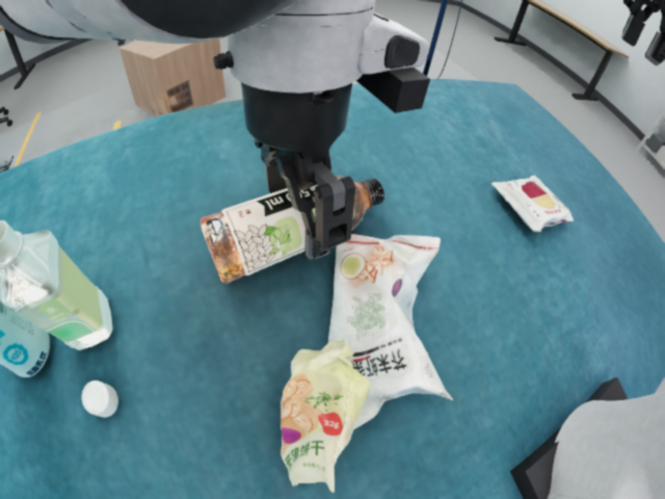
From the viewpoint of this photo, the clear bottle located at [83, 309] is 22.3 cm away.
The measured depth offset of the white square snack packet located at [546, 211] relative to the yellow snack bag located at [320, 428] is 19.3 cm.
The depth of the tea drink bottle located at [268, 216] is 28.8 cm.
